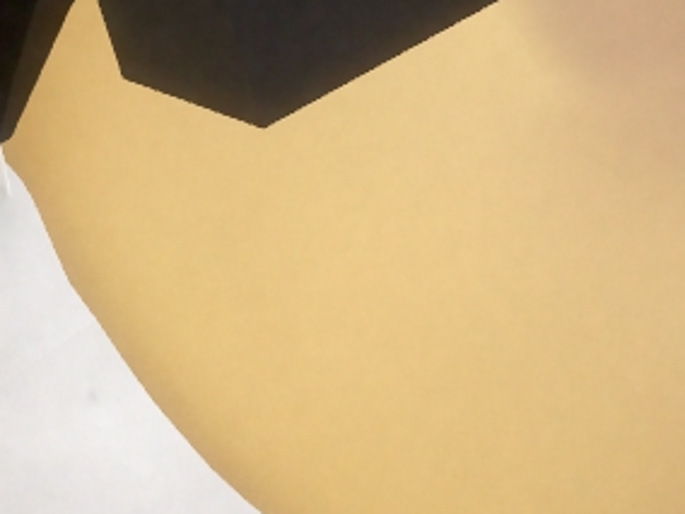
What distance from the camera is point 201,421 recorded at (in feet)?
1.157

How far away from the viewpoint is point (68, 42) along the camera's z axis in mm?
368

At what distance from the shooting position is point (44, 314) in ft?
1.090

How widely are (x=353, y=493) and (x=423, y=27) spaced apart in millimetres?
156

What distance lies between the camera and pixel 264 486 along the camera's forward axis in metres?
0.352

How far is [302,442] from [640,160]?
7.8 centimetres

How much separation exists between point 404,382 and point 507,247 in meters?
0.030

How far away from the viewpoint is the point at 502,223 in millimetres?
378

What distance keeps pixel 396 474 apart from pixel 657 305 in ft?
0.177

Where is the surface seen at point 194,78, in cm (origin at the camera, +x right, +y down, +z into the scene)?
(-1.3, -1.6, 20.8)

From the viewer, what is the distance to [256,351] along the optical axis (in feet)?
1.178

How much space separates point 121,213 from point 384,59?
0.158 meters

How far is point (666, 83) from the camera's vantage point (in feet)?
1.300

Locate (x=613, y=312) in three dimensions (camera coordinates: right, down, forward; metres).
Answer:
(0.043, 0.009, 0.378)

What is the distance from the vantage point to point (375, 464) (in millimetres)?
358

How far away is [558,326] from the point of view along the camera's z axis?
0.375 m

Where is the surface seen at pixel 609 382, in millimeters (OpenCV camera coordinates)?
(42, 20, 374)

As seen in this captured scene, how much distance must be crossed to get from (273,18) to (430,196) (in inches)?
7.00
